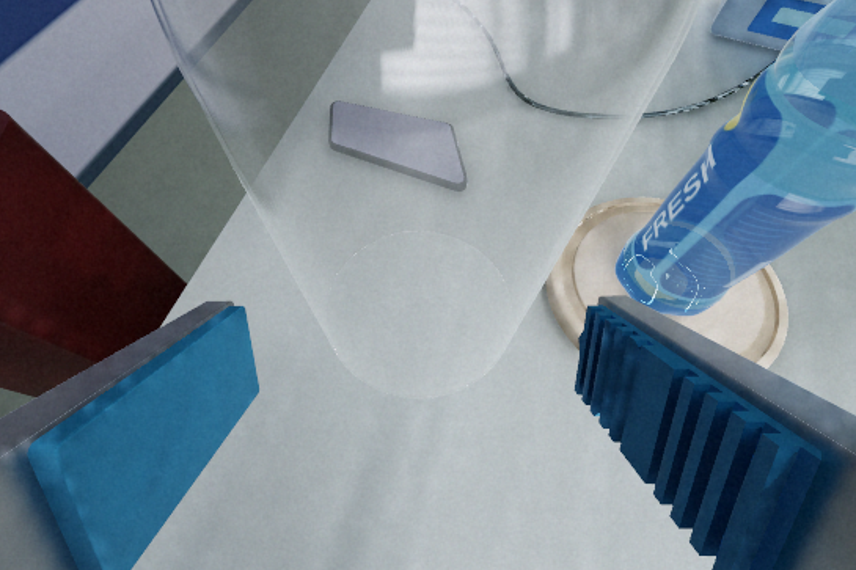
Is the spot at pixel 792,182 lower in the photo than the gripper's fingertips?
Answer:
No.
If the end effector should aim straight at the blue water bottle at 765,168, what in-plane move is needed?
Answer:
Shift it 153 millimetres to the right and 39 millimetres up.
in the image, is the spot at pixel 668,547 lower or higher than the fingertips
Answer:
The spot at pixel 668,547 is lower in the image.
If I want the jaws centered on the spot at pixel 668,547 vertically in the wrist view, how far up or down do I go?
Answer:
You need 168 millimetres down.
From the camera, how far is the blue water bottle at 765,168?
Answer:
About 166 millimetres from the camera.
